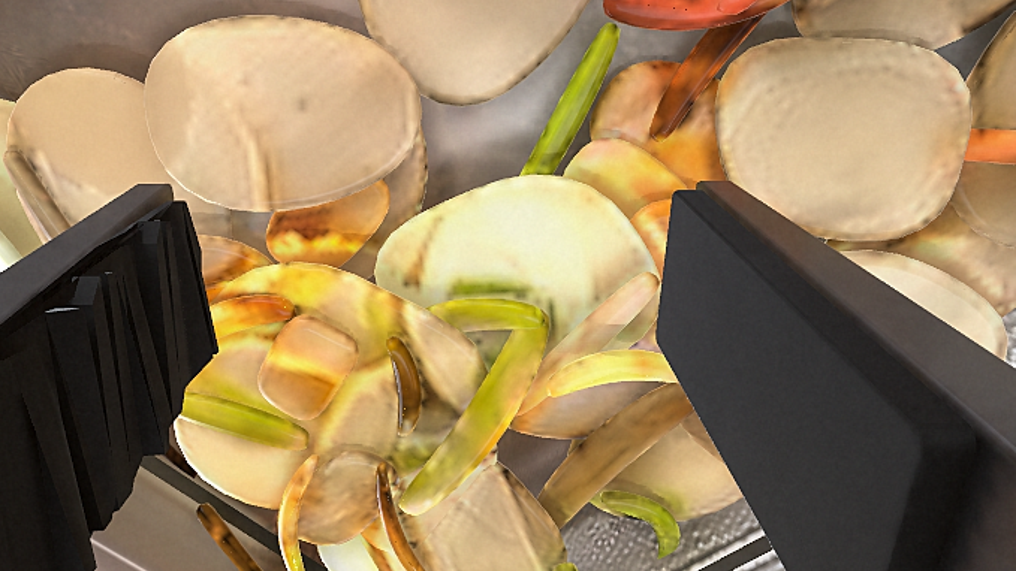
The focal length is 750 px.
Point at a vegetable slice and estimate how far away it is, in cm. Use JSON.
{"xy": [320, 106], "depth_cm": 13.4}
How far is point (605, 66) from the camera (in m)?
0.133
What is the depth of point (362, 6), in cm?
13.2
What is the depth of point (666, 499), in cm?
17.3
